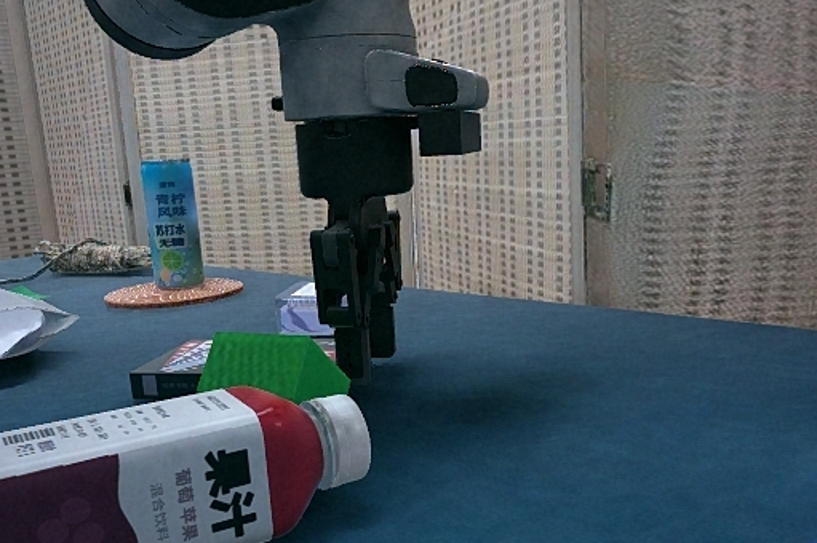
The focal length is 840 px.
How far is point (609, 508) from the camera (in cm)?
36.9
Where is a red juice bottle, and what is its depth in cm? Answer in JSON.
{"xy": [112, 468], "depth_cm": 31.1}
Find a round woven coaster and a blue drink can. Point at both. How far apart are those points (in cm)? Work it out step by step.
Round woven coaster: pixel (187, 297), depth ≈ 91.5 cm
Blue drink can: pixel (184, 261), depth ≈ 95.5 cm
Gap in the image plane ≈ 4.6 cm
Depth gap = 95.5 - 91.5 = 4.0 cm
Distance = sqrt(gap in the image plane^2 + depth gap^2) = sqrt(4.6^2 + 4.0^2) = 6.1 cm
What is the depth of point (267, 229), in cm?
133.1
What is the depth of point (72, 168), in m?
1.593
